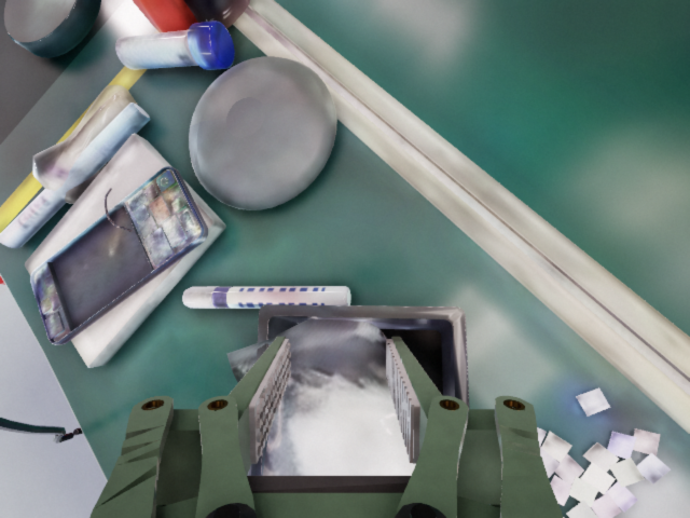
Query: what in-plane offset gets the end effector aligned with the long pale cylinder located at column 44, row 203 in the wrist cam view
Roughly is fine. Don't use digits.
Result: twenty-eight centimetres left, nine centimetres up
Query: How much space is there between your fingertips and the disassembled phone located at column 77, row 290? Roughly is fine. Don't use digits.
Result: twenty-five centimetres
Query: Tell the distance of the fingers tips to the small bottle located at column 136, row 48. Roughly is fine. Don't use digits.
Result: thirty-two centimetres
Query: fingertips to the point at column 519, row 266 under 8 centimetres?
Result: no
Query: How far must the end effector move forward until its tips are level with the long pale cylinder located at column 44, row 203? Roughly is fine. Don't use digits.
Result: thirteen centimetres
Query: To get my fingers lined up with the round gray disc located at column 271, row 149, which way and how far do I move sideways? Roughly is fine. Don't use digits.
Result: five centimetres left
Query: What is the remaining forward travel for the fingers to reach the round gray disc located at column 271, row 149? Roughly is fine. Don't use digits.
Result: seven centimetres
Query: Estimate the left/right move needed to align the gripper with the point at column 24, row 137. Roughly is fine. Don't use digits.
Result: thirty-five centimetres left
